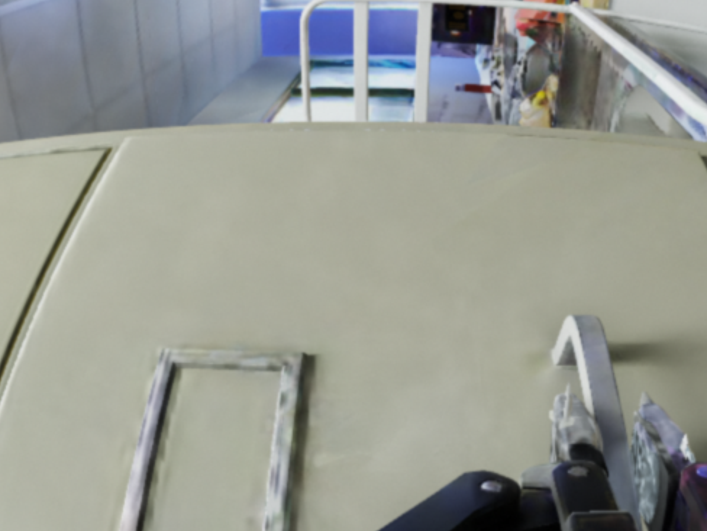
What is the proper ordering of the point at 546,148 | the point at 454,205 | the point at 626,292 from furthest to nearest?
1. the point at 546,148
2. the point at 454,205
3. the point at 626,292

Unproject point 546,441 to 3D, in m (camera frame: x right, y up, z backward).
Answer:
(0.059, -0.055, -0.174)

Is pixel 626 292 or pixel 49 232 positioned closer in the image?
pixel 626 292

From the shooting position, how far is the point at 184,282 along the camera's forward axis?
0.230m

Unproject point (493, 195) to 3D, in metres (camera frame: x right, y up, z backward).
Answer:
(0.060, 0.031, -0.251)

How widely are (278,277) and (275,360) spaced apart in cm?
3.9

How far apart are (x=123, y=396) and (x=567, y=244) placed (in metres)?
0.179

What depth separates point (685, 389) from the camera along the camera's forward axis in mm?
180

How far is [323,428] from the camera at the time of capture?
0.604 feet

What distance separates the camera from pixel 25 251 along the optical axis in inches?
10.25

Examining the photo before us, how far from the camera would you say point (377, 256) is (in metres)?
0.232

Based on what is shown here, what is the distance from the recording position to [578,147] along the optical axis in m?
0.272

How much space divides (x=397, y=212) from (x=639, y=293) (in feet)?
0.340

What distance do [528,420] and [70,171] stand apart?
261 millimetres

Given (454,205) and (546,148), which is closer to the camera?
(454,205)

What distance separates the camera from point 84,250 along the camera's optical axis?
248 mm

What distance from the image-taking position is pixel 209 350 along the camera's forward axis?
20.5 centimetres

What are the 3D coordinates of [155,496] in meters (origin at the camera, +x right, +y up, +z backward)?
(-0.065, -0.070, -0.172)

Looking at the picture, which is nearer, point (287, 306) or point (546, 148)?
point (287, 306)

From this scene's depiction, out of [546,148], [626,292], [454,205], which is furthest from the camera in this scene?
[546,148]

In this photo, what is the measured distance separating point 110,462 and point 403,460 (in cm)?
9.7

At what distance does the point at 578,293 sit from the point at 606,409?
0.244 feet

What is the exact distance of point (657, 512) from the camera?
4.59 inches
